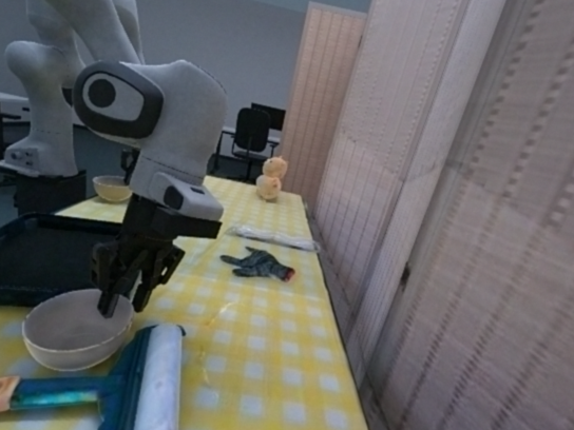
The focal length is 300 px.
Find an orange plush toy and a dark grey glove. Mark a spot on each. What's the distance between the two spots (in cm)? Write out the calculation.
Orange plush toy: at (269, 171), depth ≈ 125.2 cm
Dark grey glove: at (266, 265), depth ≈ 69.0 cm
Offset in the image plane ≈ 30.2 cm
Depth offset = 125.2 - 69.0 = 56.2 cm
Distance = √(offset in the image plane² + depth offset²) = √(30.2² + 56.2²) = 63.8 cm
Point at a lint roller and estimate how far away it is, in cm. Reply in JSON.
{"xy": [21, 392], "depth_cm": 30.4}
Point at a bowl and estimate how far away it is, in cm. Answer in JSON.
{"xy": [56, 320], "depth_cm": 39.7}
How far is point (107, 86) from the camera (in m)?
0.337
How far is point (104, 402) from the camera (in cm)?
31.7
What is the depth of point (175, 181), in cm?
35.6
